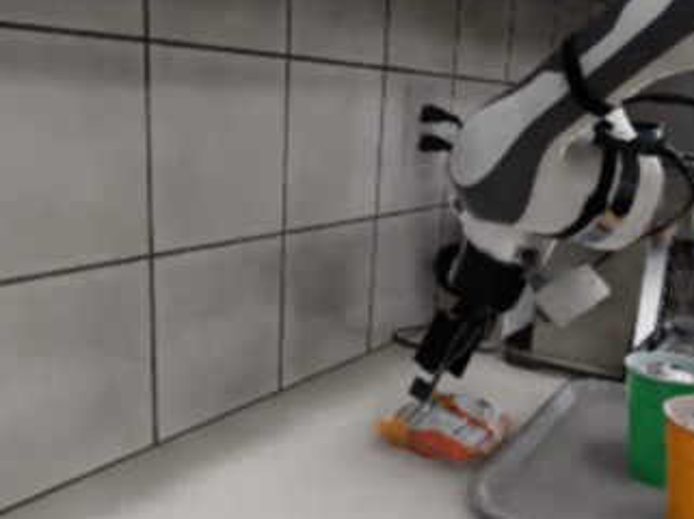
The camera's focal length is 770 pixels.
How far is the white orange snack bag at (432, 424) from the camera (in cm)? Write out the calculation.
True span ≈ 12.8 cm
Endpoints: (389, 417), (505, 436)
Span in pixels = √((505 − 389)² + (436 − 417)²) = 118 px
Distance = focal length × true span / span in pixels = 770 × 12.8 / 118 = 83.5 cm
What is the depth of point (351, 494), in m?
0.731
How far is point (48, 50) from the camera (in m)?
0.629
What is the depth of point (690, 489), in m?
0.635
